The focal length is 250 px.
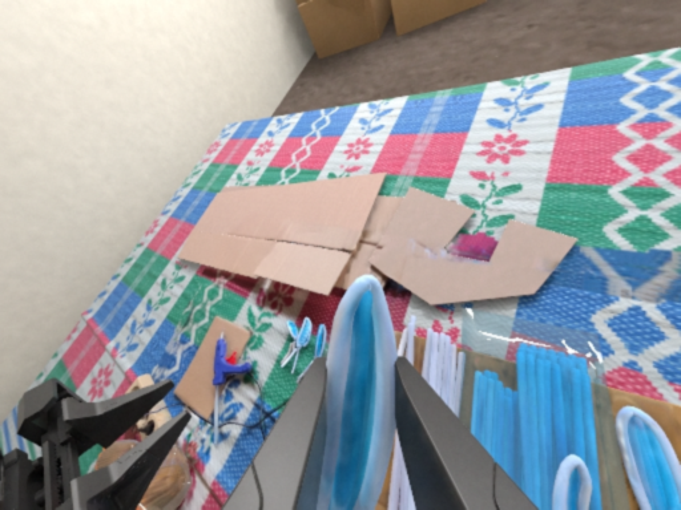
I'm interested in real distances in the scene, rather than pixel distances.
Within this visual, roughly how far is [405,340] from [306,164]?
2.777ft

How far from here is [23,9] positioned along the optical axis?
0.847m

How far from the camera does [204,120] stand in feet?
4.588

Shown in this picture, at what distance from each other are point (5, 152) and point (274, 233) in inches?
39.63

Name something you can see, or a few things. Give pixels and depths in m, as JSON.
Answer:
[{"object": "long white stick", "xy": [434, 380], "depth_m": 0.230}, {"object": "flattened cardboard box", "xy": [232, 242], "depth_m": 0.873}]

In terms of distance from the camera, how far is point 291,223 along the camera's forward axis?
0.794 metres

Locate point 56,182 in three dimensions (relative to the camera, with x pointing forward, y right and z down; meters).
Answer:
(0.978, -1.126, -0.288)

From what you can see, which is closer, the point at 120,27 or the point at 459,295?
the point at 459,295

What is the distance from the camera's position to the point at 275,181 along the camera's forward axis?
981mm

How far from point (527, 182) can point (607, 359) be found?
0.378 m

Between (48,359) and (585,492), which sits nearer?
(585,492)

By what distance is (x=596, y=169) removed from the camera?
518 mm

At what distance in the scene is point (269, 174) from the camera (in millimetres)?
1023

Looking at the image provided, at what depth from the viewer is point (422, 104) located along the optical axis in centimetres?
85.2

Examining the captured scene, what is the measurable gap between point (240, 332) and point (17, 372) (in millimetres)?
1072

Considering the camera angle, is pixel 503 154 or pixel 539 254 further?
pixel 503 154

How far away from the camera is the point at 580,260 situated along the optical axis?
0.454 metres

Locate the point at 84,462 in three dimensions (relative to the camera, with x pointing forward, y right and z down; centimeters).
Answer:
(69.6, -72.3, 58.7)
